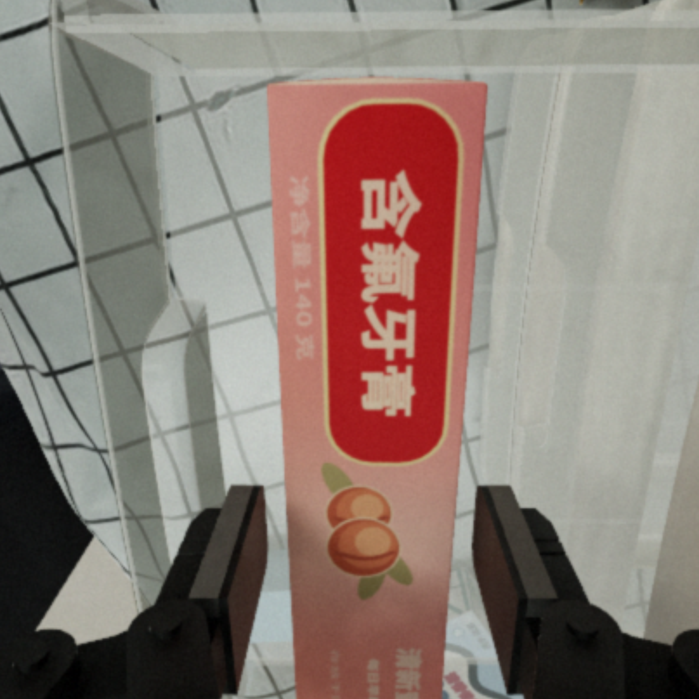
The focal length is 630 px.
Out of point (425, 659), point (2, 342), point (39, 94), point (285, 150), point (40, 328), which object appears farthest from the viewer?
point (2, 342)

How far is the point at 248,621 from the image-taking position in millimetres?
124

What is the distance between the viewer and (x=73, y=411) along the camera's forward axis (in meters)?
0.329

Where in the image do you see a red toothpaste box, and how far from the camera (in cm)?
(339, 290), 12.3 cm

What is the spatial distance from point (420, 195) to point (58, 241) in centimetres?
23.5

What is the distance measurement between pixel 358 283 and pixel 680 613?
0.094m

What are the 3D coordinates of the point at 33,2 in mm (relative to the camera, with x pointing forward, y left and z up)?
(264, 128, 141)

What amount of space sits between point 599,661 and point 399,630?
0.232 feet

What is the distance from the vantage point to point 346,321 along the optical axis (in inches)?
4.93

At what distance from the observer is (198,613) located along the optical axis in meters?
0.101

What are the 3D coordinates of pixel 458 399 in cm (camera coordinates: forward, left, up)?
(13.0, -2.3, -1.0)

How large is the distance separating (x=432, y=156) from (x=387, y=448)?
0.197ft

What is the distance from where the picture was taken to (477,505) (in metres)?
0.139

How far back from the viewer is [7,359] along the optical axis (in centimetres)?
35.5

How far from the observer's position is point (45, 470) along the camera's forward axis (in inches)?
24.51

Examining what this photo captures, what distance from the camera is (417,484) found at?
138mm

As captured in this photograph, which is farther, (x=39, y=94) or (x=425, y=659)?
(x=39, y=94)

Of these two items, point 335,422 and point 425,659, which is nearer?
point 335,422
